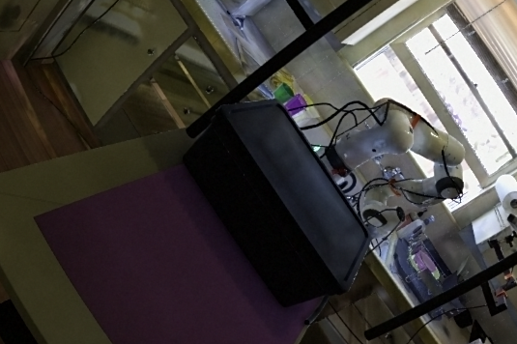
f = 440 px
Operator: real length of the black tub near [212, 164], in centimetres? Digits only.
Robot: 45.7
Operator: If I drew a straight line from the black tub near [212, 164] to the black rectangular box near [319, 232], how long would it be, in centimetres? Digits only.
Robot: 29.7
